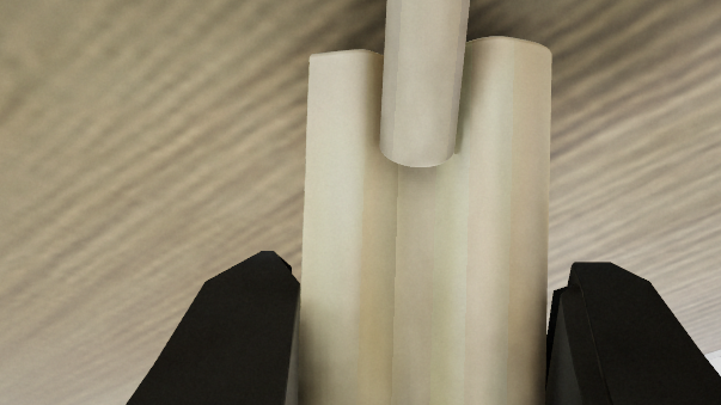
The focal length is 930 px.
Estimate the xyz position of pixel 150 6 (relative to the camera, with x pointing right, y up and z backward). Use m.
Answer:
(-0.028, 0.026, -0.124)

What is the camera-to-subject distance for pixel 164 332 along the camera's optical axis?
0.221 metres

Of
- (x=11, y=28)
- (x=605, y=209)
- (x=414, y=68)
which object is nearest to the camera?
(x=414, y=68)

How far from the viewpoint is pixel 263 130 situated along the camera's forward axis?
0.491 ft

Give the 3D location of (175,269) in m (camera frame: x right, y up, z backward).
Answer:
(-0.038, -0.014, -0.192)

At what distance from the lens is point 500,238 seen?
0.345ft

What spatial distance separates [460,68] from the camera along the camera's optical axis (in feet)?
0.333

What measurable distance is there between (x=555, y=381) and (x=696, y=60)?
0.056 metres

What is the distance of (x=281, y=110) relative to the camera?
145 mm

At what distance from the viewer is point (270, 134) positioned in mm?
151

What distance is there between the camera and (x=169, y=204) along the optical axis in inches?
6.67

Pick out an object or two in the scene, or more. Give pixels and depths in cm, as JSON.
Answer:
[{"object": "thin wooden stick", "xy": [428, 6], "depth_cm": 9.5}]

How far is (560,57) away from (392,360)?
5.3 cm

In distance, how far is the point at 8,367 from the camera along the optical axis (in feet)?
0.783

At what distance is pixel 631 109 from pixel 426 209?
5.0 centimetres

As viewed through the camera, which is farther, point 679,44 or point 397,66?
point 679,44

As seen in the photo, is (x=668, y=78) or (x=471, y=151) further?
(x=668, y=78)

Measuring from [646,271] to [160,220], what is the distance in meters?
0.102
